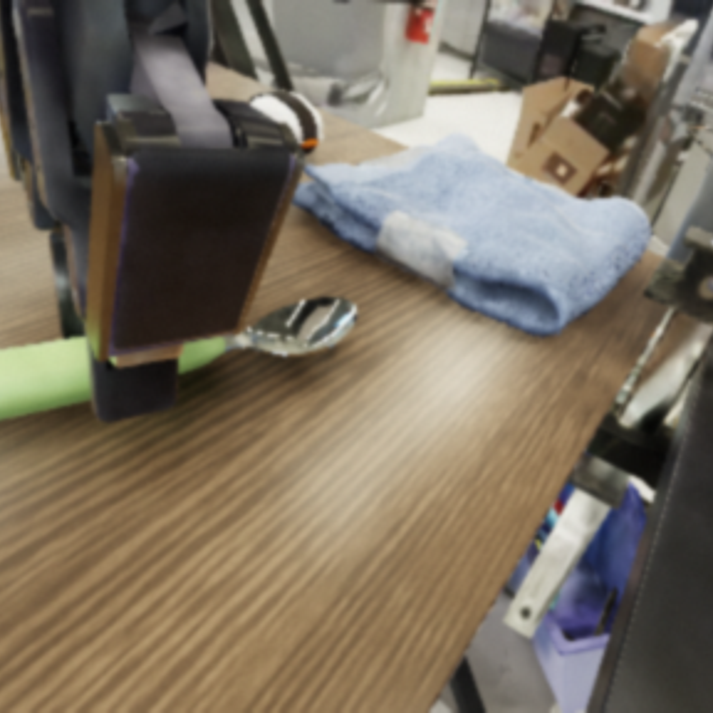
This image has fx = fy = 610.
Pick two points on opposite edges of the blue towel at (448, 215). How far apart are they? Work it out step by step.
True size ≈ 16.3 cm
Edge pixels: (326, 165), (616, 283)
Size in the image = √((616 − 326)² + (283 − 165)²) = 313 px
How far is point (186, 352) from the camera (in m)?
0.203
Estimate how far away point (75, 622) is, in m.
0.140
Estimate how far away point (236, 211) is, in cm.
11.3
